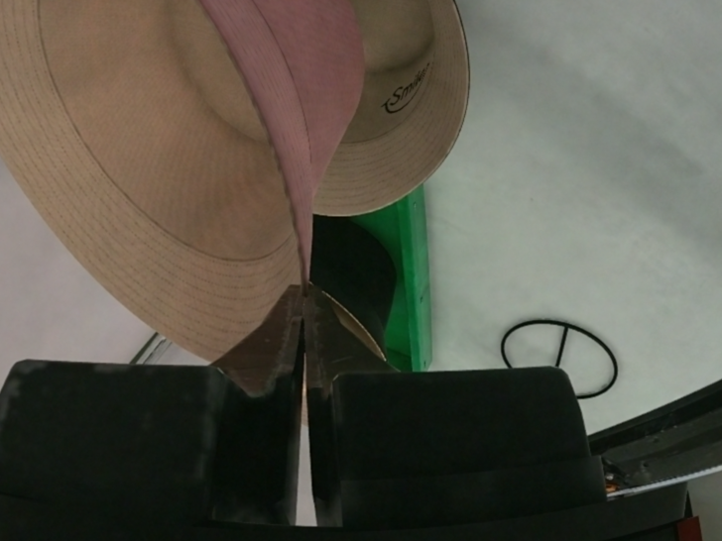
which of the black wire hat stand at <601, 392> and the point at <320, 415> does the camera see from farther away The black wire hat stand at <601, 392>
which of the bucket hat at <169, 152> and the point at <407, 83> does the camera see from farther away The point at <407, 83>
which of the point at <190, 192> and the point at <279, 234> does the camera see from farther away The point at <190, 192>
which of the point at <106, 190> and the point at <399, 106> does the camera see from farther away The point at <399, 106>
What is the distance between the bucket hat at <169, 152> and the black wire hat stand at <601, 392>, measured point to point? Answer in inches. 20.3 inches
is the point at <229, 236> closer than 5 inches to the camera No
How far apart are the point at <279, 234> and the point at <399, 106> in real space, point to point? Answer in inches. 5.9 inches
Measure the point at <106, 190> to the point at <229, 236>, straight line. Answer in inches. 3.5 inches
